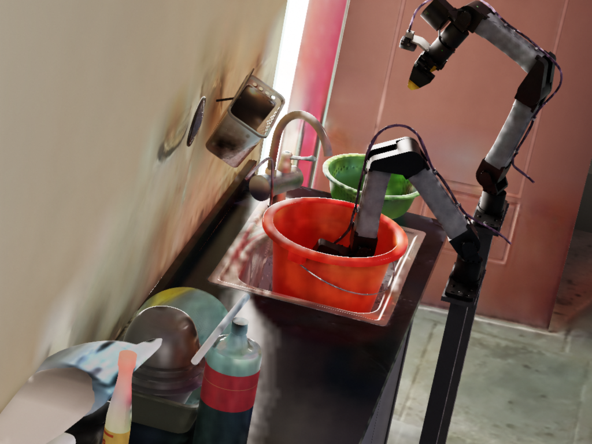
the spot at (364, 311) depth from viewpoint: 4.51m
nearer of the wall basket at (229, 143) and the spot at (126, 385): the spot at (126, 385)
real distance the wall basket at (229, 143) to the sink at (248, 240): 0.39m
